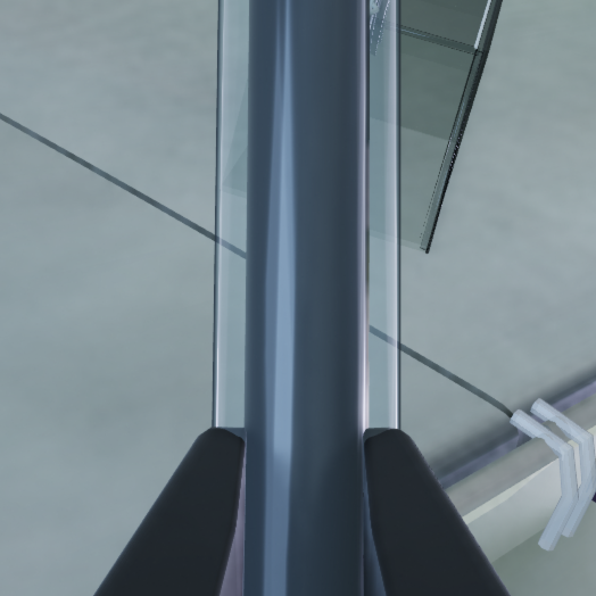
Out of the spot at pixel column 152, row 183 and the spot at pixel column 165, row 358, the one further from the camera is the spot at pixel column 152, row 183.
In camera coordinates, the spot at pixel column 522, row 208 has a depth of 0.41 metres.
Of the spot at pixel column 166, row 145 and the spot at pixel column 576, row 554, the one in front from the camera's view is the spot at pixel column 166, row 145.
